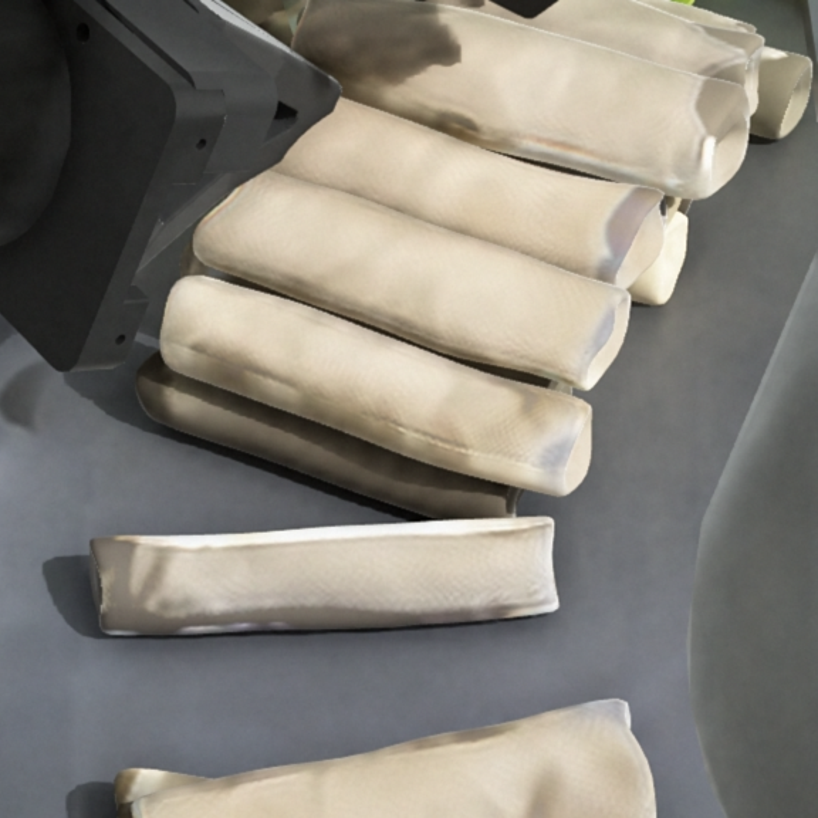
the spring roll at (x=494, y=581) size along longest axis	0.098 meters.
the spring roll at (x=494, y=581) grasp width	0.022 meters.
sensor-to-spring roll at (x=494, y=581) distance	0.524 meters.
